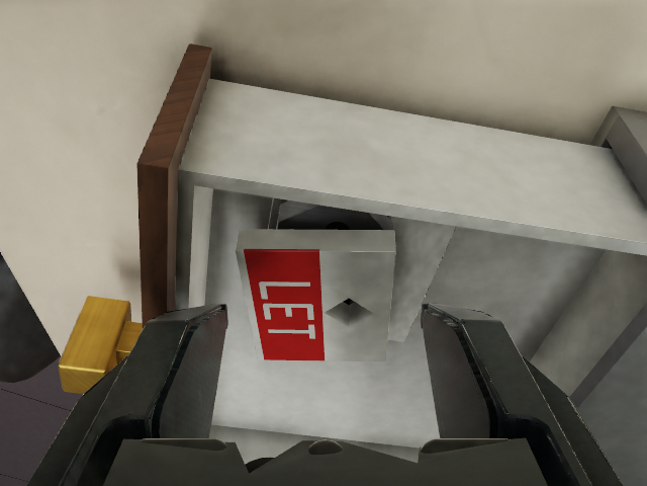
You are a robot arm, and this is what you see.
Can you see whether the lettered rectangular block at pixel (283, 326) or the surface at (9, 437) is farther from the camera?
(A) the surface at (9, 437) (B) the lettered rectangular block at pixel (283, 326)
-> (A) the surface at (9, 437)
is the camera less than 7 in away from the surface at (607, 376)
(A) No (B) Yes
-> (B) Yes
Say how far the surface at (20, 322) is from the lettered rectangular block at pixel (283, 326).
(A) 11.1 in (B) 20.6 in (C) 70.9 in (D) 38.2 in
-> (A) 11.1 in
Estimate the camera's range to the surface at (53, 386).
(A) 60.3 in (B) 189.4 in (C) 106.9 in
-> (A) 60.3 in
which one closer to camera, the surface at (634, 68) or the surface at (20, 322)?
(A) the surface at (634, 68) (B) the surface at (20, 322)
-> (A) the surface at (634, 68)
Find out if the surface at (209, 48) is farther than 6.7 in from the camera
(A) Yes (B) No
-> (B) No
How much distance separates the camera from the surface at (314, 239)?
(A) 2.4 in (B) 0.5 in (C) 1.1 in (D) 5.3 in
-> (D) 5.3 in
